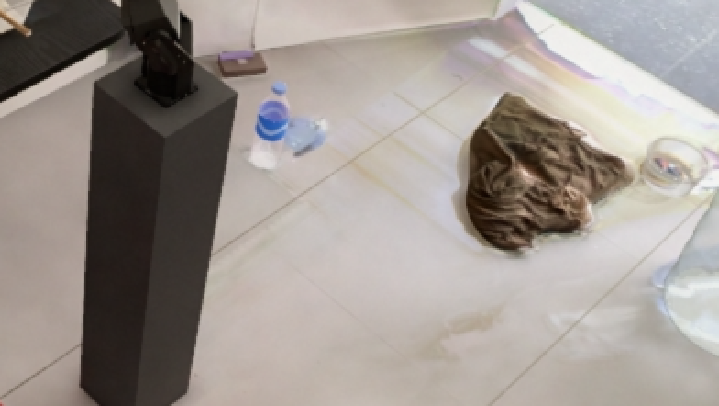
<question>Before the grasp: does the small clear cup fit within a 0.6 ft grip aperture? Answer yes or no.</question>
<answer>Yes</answer>
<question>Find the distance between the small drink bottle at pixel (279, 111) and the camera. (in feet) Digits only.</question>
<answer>7.7</answer>
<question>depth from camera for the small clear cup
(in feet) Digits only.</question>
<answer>8.5</answer>
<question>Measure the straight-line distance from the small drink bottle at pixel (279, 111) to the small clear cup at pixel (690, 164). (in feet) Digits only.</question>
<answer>3.3</answer>
